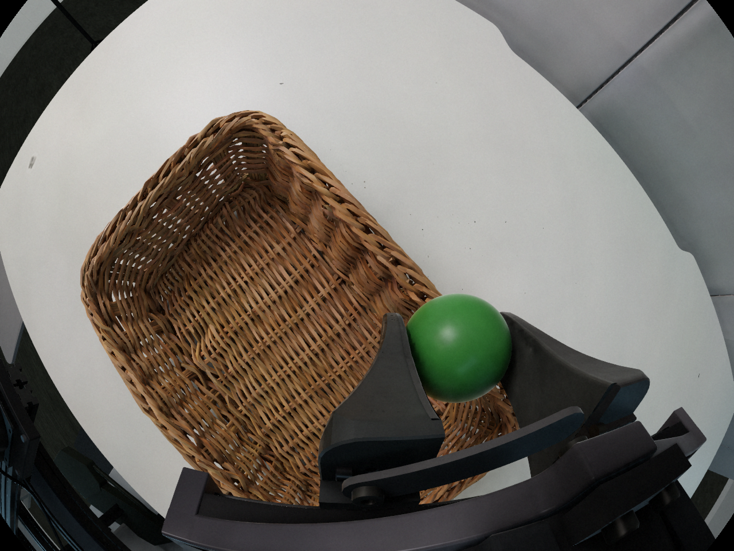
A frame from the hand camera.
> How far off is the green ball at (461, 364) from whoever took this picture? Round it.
Approx. 0.09 m.
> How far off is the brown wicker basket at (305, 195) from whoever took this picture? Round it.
Approx. 0.18 m.
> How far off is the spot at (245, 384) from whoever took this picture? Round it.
Approx. 0.21 m.
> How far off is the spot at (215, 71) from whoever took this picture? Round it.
Approx. 0.24 m.
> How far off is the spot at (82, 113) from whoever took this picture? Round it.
Approx. 0.23 m.
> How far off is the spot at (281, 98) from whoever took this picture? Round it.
Approx. 0.24 m.
